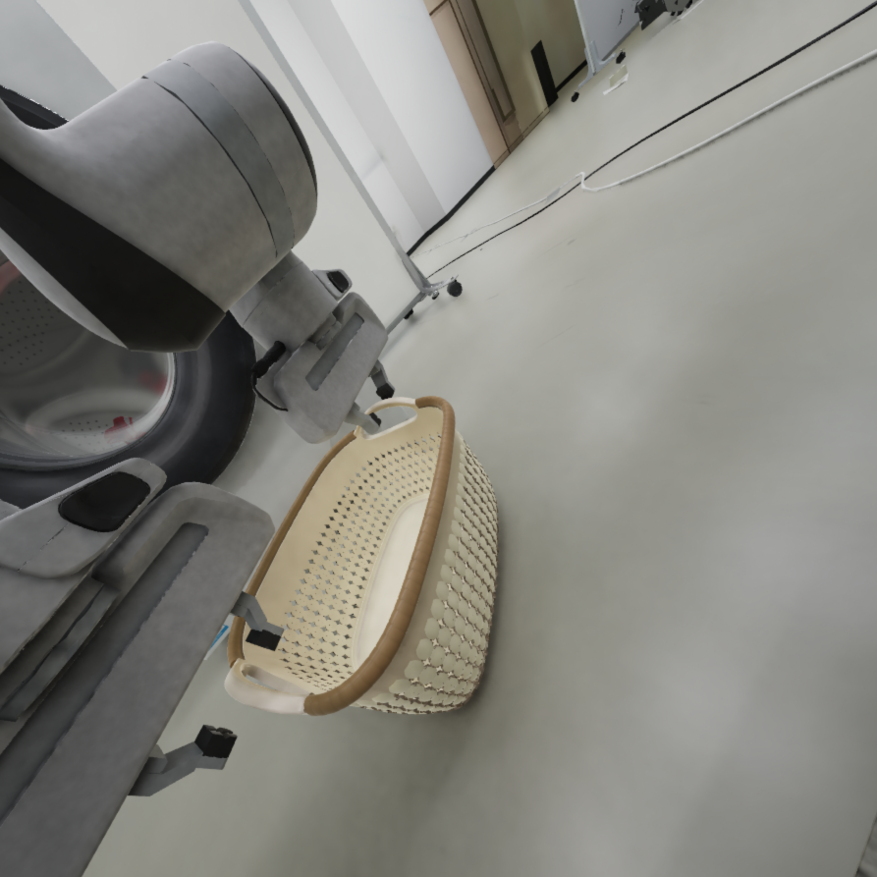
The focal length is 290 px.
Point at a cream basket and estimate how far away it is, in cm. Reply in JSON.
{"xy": [432, 670], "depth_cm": 19.7}
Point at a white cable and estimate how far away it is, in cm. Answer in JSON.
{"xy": [714, 137], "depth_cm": 57.3}
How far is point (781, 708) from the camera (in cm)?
15.9
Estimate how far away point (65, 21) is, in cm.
64.7
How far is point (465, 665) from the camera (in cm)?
22.3
